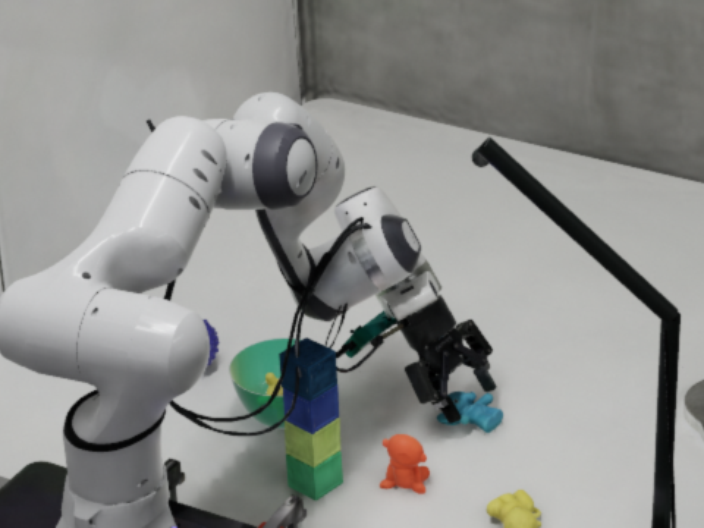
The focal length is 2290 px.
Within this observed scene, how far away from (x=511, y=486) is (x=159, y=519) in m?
0.642

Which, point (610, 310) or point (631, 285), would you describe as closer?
point (631, 285)

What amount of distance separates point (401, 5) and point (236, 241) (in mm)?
565

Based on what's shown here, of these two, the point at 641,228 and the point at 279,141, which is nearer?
the point at 279,141

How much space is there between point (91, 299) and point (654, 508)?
711 mm

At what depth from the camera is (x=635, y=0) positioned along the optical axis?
3763 mm

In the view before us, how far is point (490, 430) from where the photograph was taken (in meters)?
3.243

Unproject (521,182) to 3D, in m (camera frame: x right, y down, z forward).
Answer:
(0.181, -0.087, 2.452)

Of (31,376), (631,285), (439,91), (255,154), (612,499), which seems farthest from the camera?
(439,91)

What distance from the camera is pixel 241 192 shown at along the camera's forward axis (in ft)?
8.995

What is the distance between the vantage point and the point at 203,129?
267.9cm

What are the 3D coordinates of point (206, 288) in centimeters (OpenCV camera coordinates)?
(-23.0, 3.8, 361.8)

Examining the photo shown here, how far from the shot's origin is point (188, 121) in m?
2.683

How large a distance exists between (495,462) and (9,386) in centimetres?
74.1

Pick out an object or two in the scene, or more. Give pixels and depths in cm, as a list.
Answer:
- yellow toy (505,505): 304.6 cm
- light green block (310,448): 308.3 cm
- blue block (305,417): 306.5 cm
- red orange toy animal (405,468): 311.5 cm

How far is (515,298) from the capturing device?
3.558 meters

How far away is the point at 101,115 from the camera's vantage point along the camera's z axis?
3.614m

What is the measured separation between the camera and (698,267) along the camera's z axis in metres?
3.619
